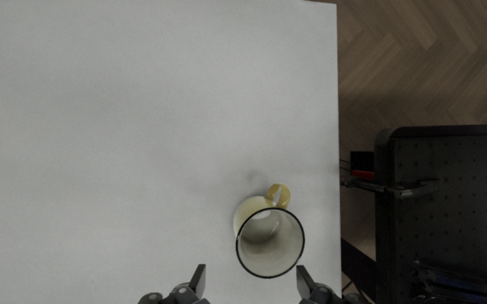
**Relative to the gripper, is the yellow mug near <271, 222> on the left? True or false?**
False

**How far is it from the fingertips to pixel <428, 230>?**
323 millimetres

**Horizontal alignment with pixel <393, 275> requires moving which way, left or right?**
Right

**What side-to-side motion aligns the claw with pixel <295, 168>?**
Right by 91 millimetres

